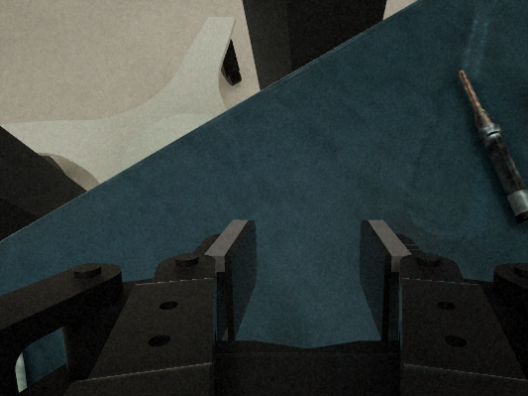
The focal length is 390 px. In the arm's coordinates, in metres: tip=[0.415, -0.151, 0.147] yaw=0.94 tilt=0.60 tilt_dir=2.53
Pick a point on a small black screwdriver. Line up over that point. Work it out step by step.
Small black screwdriver: pixel (523, 206)
Going straight down, the gripper lands at: (310, 297)
Gap right in the picture ≈ 0.117 m
Gap up in the picture ≈ 0.047 m
Picture right, in the arm's axes = (cos(yaw), sin(yaw)) = (cos(0.94), sin(0.94)) = (0.590, 0.808)
Picture up, in the arm's axes = (-sin(yaw), cos(yaw)) = (-0.808, 0.590)
Move = gap right * picture right + gap up * picture up = 0.117 * (0.590, 0.808) + 0.047 * (-0.808, 0.590) = (0.031, 0.122) m
New position = tip + move = (0.415, -0.151) + (0.031, 0.122) = (0.446, -0.029) m
Distance to move = sqrt(0.031^2 + 0.122^2) = 0.126 m
Lined up to begin with (within 0.02 m)? 0.126 >= 0.02, so no
